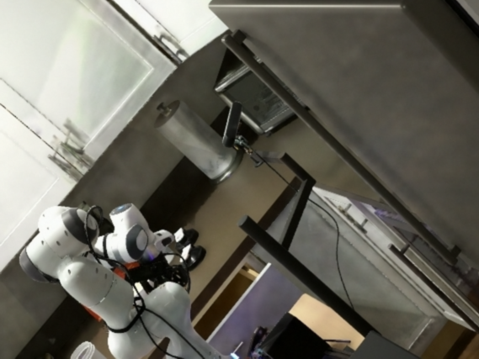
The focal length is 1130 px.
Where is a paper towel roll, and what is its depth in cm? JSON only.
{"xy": [199, 150], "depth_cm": 393.3}
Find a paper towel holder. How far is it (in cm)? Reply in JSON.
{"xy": [240, 157], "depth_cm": 399.8}
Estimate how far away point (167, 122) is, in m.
3.874
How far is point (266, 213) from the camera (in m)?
3.578
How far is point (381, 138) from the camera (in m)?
2.342
